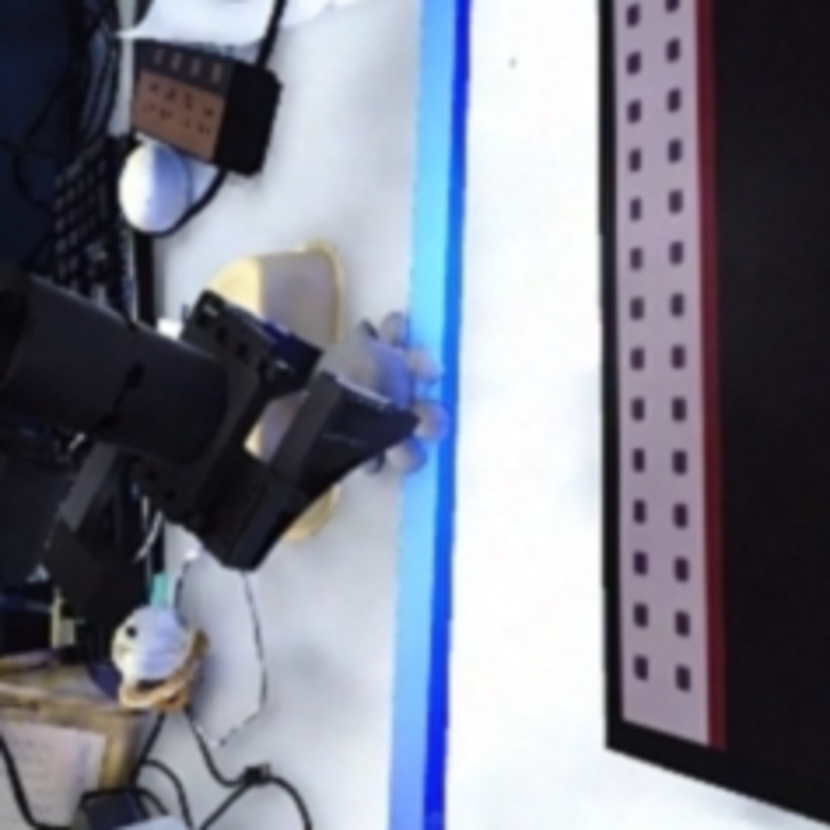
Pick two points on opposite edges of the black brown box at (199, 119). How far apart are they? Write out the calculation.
Physical span ≈ 7.0 cm
Edges: (191, 157), (216, 52)
Span in pixels = √((216 - 191)² + (157 - 52)²) = 108 px
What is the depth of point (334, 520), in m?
0.66
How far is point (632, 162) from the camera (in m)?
0.37
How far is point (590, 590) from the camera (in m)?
0.48
